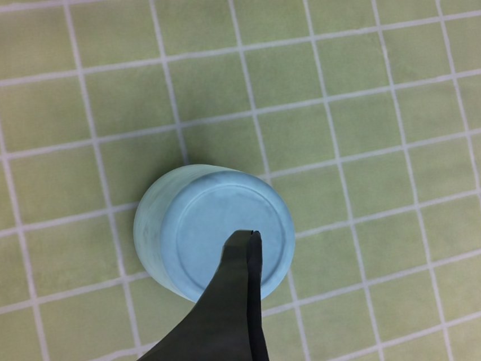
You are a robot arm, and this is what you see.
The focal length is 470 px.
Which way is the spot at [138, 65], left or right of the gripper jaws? left
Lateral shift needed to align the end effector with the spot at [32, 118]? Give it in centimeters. left: 15.6 centimeters
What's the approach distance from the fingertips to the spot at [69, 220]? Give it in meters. about 0.122 meters
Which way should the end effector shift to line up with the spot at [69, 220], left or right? left
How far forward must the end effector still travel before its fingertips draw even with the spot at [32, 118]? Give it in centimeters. about 14.4 centimeters
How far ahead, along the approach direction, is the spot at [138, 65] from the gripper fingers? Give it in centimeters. about 17.1 centimeters
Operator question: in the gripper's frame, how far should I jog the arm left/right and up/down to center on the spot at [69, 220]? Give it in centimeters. left: 13.6 centimeters; down: 6.0 centimeters
